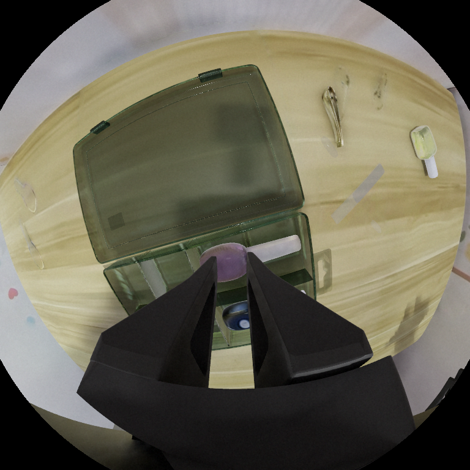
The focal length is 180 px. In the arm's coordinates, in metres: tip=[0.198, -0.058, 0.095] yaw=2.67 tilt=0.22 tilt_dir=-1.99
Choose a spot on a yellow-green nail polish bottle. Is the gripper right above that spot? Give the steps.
Yellow-green nail polish bottle: pixel (420, 143)
Spot straight below the gripper: (233, 230)
Offset right in the picture ≈ 0.214 m
Offset up in the picture ≈ 0.114 m
Picture right, in the arm's axes = (cos(yaw), sin(yaw)) = (cos(2.67), sin(2.67)) = (-0.891, 0.454)
Picture up, in the arm's axes = (-sin(yaw), cos(yaw)) = (-0.454, -0.891)
Move = offset right × picture right + offset up × picture up = 0.214 × (-0.891, 0.454) + 0.114 × (-0.454, -0.891) = (-0.242, -0.004) m
Goal = tip + move = (0.198, -0.058) + (-0.242, -0.004) = (-0.044, -0.062) m
Length of the move = √((-0.242)² + (-0.004)²) = 0.242 m
Lined up (within 0.02 m)? 0.242 ≥ 0.02, so no
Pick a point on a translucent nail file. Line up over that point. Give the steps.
Translucent nail file: pixel (377, 174)
Spot straight below the gripper: (233, 230)
Offset right in the picture ≈ 0.148 m
Offset up in the picture ≈ 0.064 m
Picture right, in the arm's axes = (cos(yaw), sin(yaw)) = (cos(2.67), sin(2.67)) = (-0.891, 0.454)
Picture up, in the arm's axes = (-sin(yaw), cos(yaw)) = (-0.454, -0.891)
Move = offset right × picture right + offset up × picture up = 0.148 × (-0.891, 0.454) + 0.064 × (-0.454, -0.891) = (-0.161, 0.010) m
Goal = tip + move = (0.198, -0.058) + (-0.161, 0.010) = (0.037, -0.048) m
Length of the move = √((-0.161)² + 0.010²) = 0.161 m
Lined up to begin with (within 0.02 m)? 0.161 ≥ 0.02, so no
